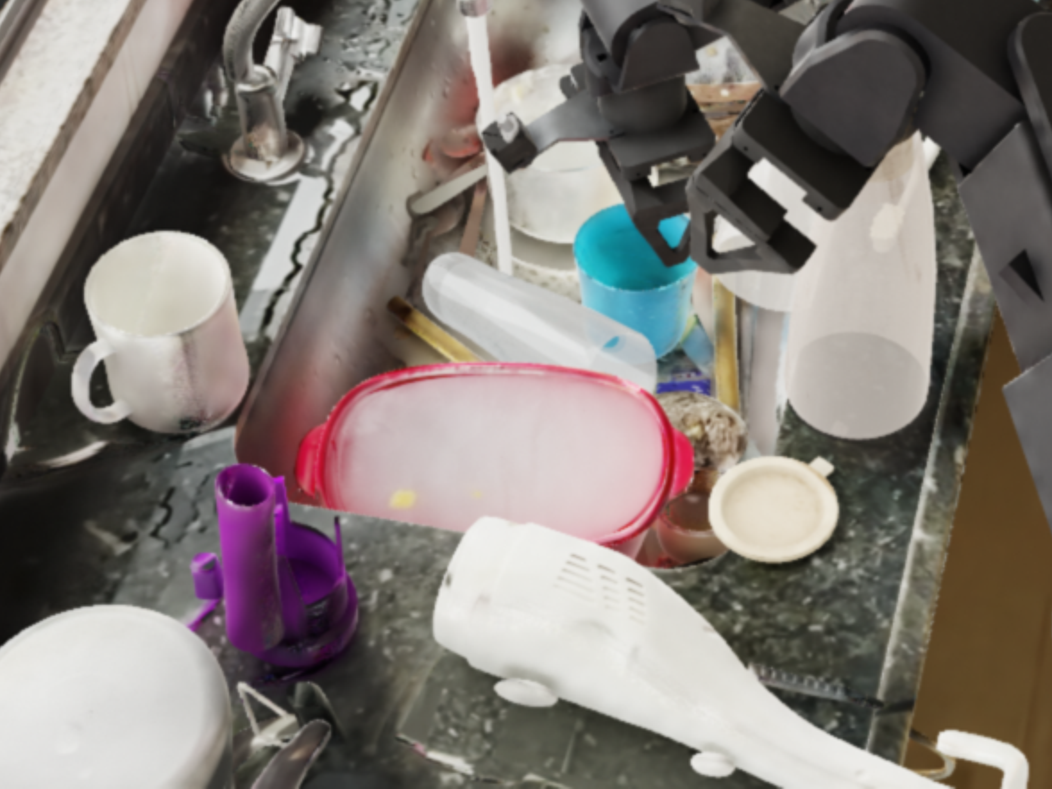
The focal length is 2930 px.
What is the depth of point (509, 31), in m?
2.230
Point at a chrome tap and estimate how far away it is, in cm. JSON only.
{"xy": [272, 154], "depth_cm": 196.8}
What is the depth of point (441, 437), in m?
1.866
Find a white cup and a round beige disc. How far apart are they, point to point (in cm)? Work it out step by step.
White cup: at (144, 346), depth ≈ 174.7 cm
Round beige disc: at (764, 519), depth ≈ 177.3 cm
Difference in the image plane ≈ 38.5 cm
Depth difference = 177.3 - 174.7 = 2.6 cm
Straight-line distance = √(difference in the image plane² + depth difference²) = √(38.5² + 2.6²) = 38.6 cm
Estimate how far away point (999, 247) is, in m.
1.313
